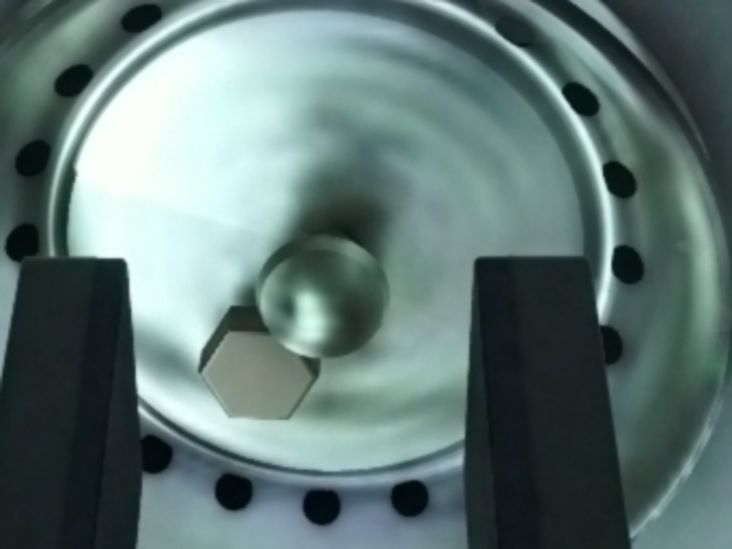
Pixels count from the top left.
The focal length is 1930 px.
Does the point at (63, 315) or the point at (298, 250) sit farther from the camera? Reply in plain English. The point at (298, 250) lies farther out.
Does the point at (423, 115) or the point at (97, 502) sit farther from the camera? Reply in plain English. The point at (423, 115) lies farther out.
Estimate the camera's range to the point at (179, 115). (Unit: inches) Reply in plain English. It's about 7.3 inches away.
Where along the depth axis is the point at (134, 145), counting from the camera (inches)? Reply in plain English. Looks like 7.3 inches.
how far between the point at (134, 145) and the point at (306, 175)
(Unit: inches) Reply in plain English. It's about 0.7 inches.
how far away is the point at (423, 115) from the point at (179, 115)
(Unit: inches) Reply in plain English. Best guess: 0.9 inches.
